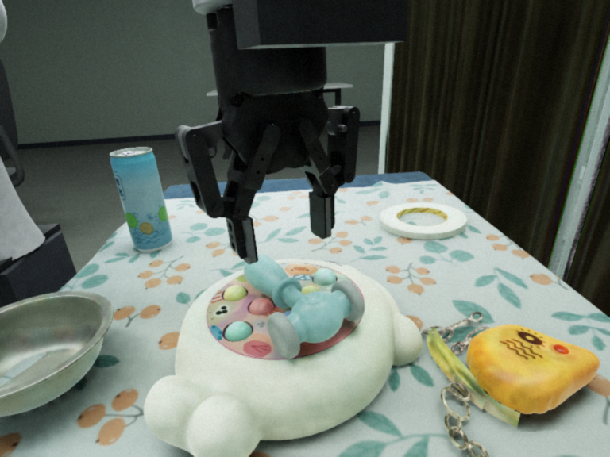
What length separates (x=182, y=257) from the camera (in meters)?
0.515

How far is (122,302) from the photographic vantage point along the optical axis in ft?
1.371

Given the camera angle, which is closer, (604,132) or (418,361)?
(418,361)

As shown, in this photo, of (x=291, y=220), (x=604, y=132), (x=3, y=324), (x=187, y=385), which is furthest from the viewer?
(x=604, y=132)

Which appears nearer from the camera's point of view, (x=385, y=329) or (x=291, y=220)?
(x=385, y=329)

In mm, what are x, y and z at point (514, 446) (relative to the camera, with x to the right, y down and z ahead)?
(141, 147, 244)

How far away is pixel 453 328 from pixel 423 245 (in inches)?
7.37

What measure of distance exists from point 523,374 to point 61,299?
40.9 centimetres

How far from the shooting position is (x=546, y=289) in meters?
0.402

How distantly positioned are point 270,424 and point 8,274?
1.548 feet

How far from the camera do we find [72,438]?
264 mm

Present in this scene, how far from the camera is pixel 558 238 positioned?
85.3cm

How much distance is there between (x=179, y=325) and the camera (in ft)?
1.241

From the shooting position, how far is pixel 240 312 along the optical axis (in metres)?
0.316

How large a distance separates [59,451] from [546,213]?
0.985 m

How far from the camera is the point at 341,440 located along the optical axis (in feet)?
0.831

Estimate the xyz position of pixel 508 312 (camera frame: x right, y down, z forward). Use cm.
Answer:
(20.9, 8.6, 37.1)
